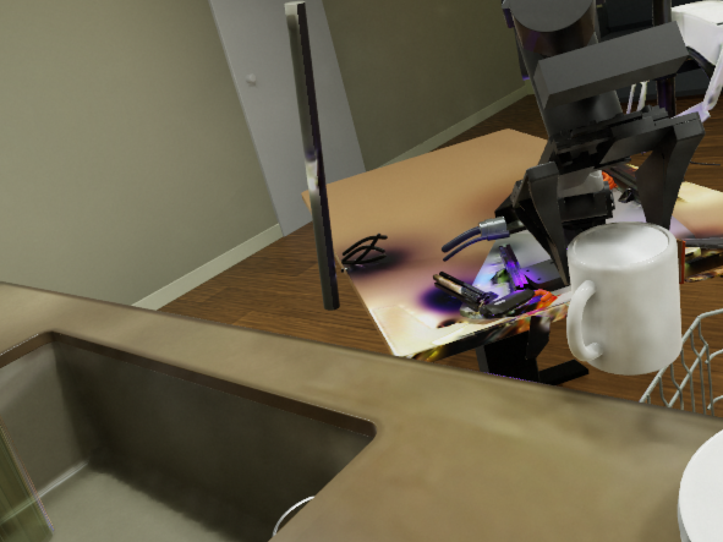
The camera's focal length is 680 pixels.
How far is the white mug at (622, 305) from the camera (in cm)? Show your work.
Real size ~ 12.3 cm
Endpoints: (618, 221), (626, 375)
Size in pixels = sqrt((626 - 618)**2 + (375 - 221)**2) = 154 px
Depth = focal length * real size / size in pixels = 680 * 12.3 / 154 = 54.3 cm
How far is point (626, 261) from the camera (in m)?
0.502
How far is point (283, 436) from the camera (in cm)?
74.0
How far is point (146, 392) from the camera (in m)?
0.939
